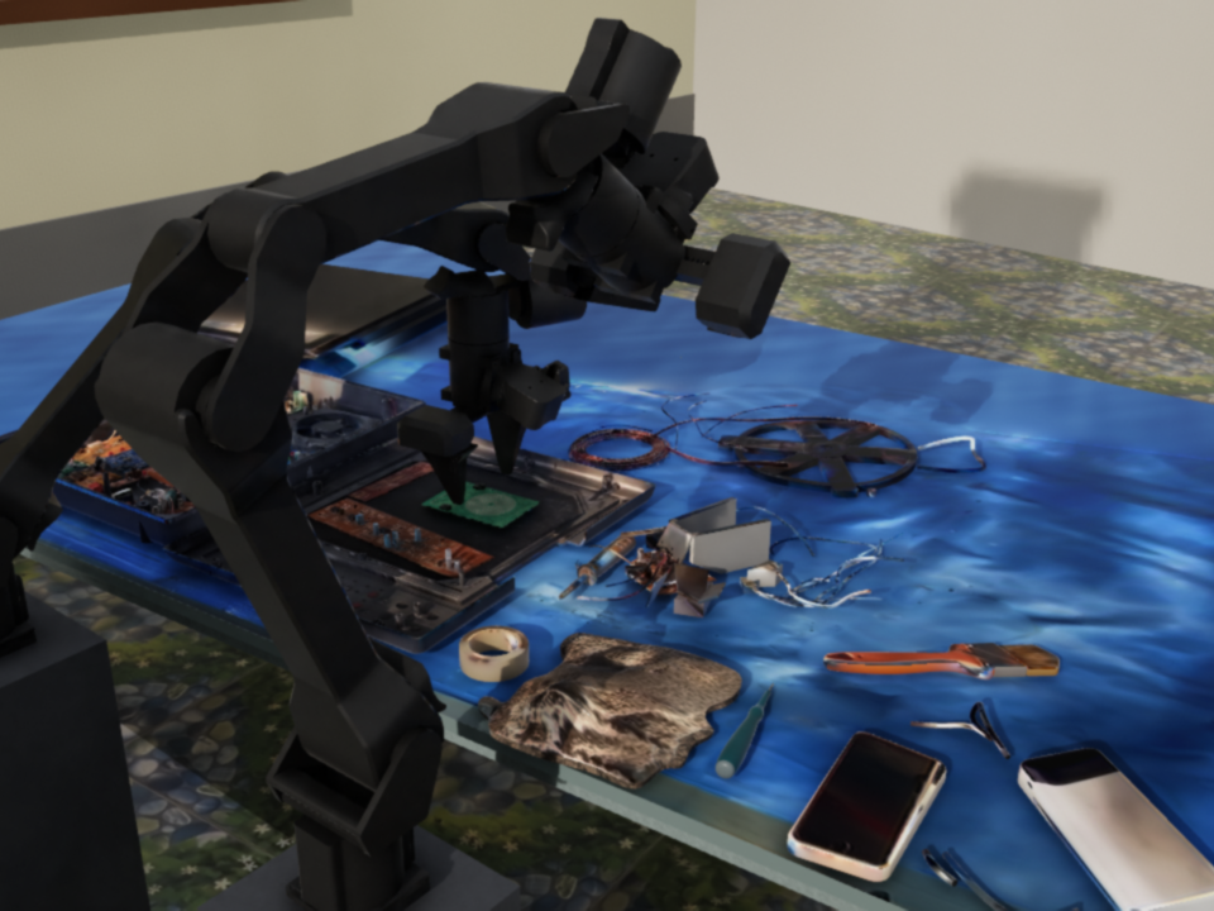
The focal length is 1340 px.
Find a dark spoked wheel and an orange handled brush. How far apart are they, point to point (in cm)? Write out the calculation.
Dark spoked wheel: pixel (839, 452), depth ≈ 144.9 cm
Orange handled brush: pixel (981, 659), depth ≈ 106.5 cm
Offset in the image plane ≈ 17.2 cm
Depth offset = 144.9 - 106.5 = 38.4 cm
Distance = √(offset in the image plane² + depth offset²) = √(17.2² + 38.4²) = 42.1 cm
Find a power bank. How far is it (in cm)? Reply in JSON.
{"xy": [1113, 829], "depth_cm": 86.7}
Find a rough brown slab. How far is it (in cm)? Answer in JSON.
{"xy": [629, 686], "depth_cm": 100.9}
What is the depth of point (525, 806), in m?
1.999
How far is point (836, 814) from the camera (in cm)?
88.7
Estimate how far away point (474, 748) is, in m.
1.041
